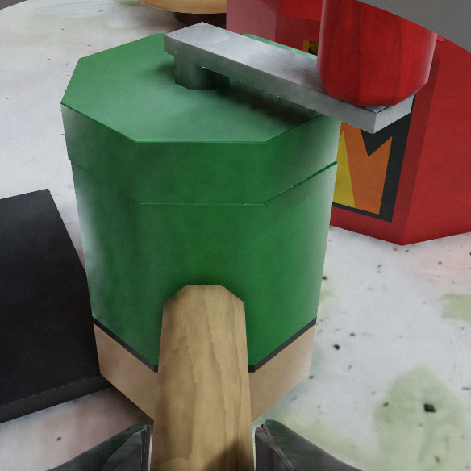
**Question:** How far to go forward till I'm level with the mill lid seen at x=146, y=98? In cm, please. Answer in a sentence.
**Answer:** For the fingertips to be even with the mill lid seen at x=146, y=98, the arm must advance 4.4 cm.

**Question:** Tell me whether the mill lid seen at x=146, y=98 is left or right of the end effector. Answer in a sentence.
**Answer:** The mill lid seen at x=146, y=98 is positioned to the gripper's left.

